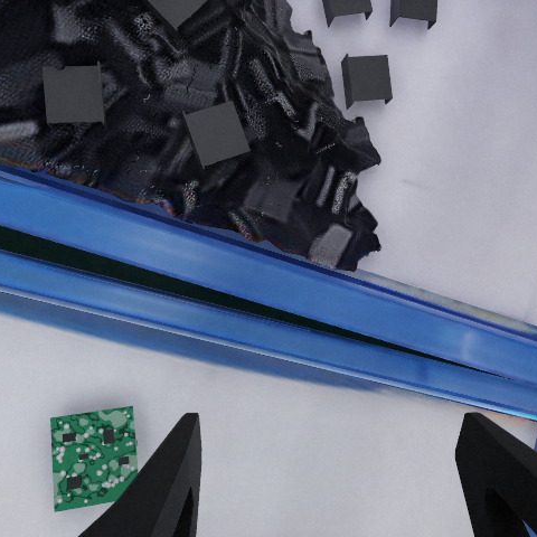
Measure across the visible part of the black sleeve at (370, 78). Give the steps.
Real span: about 2.2 cm
Opposite edges: (343, 82), (390, 76)
Span in pixels = sqrt((390 - 343)^2 + (82 - 76)^2) = 47 px
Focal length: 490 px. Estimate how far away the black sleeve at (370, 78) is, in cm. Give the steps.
Depth = focal length * real span / span in pixels = 490 * 2.2 / 47 = 22.9 cm
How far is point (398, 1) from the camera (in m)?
0.233
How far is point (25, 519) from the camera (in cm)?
20.9
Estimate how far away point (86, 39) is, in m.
0.181
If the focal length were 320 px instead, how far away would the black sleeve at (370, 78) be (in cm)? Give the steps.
Depth = focal length * real span / span in pixels = 320 * 2.2 / 47 = 15.0 cm
